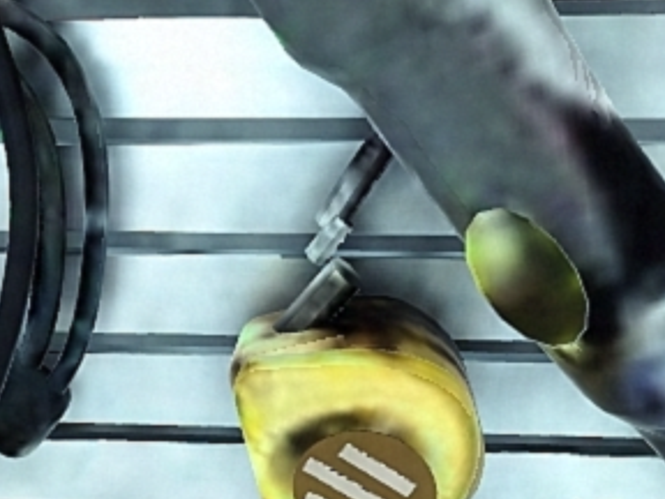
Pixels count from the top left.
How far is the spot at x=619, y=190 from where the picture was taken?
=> Approximately 17 centimeters.
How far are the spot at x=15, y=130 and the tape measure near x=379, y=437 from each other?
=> About 11 centimeters apart.
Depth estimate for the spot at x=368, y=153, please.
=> Maybe 20 centimeters.
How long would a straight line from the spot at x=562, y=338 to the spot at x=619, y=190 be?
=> Close to 3 centimeters.
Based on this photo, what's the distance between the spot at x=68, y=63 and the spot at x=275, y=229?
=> Estimated: 7 centimeters.
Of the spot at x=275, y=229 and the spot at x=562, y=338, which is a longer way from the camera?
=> It would be the spot at x=275, y=229.
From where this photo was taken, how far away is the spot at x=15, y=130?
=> 18 centimeters.
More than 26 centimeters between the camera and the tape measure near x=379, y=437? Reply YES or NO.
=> NO
